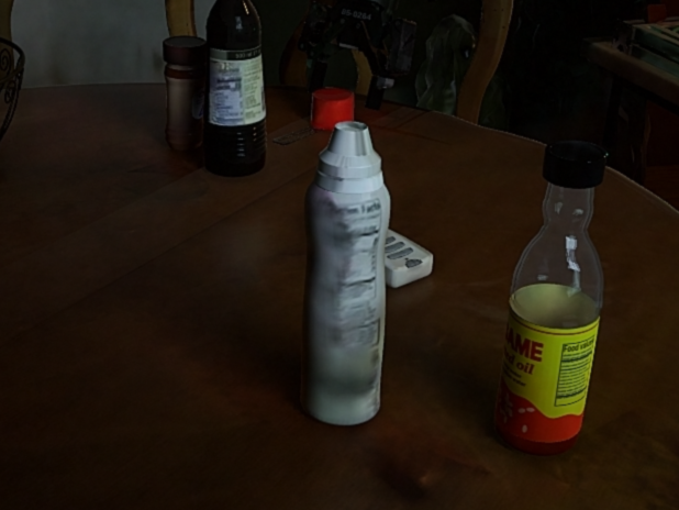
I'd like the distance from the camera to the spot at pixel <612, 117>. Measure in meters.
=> ~1.66 m
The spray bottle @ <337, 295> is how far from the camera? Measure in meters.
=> ~0.67 m
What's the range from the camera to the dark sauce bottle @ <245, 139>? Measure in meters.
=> ~1.08 m
